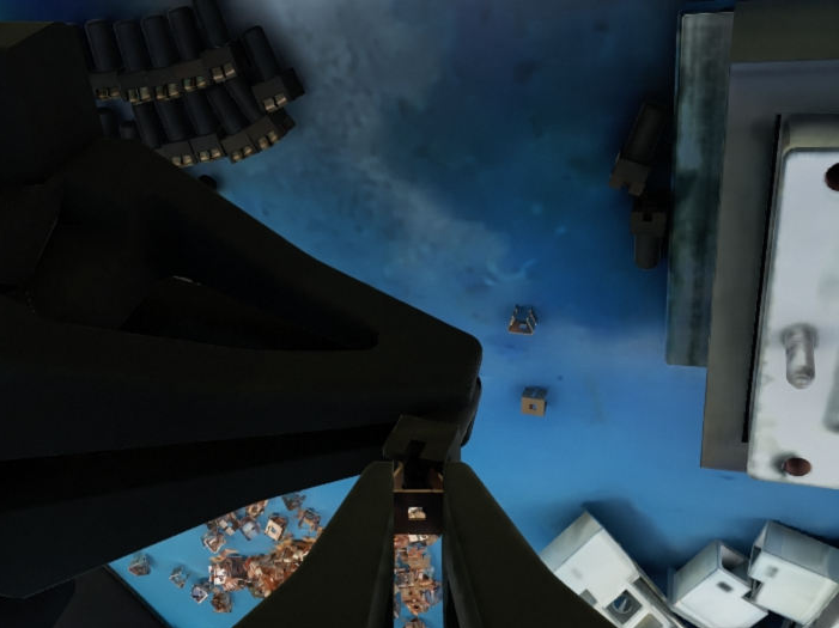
How far left or right should I steer the arm to line up with the black plunger at (229,59)?
A. 5.0 cm to the right
B. 5.0 cm to the left
Answer: B.
Estimate depth: the white housing at (792,586).
A. 44.9 cm
B. 27.3 cm
C. 73.8 cm
D. 16.6 cm
Answer: B.
Compute the lateral displacement of the white housing at (792,586) from the center of the fingertips.
A. 12.0 cm to the left
B. 12.0 cm to the right
Answer: B.
